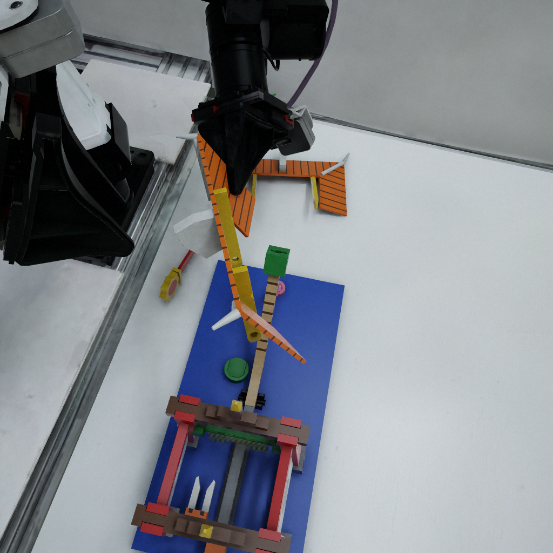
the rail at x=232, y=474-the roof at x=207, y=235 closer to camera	roof
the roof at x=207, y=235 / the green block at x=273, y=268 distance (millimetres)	147
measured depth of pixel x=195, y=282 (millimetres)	703
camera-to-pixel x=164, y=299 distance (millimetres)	662
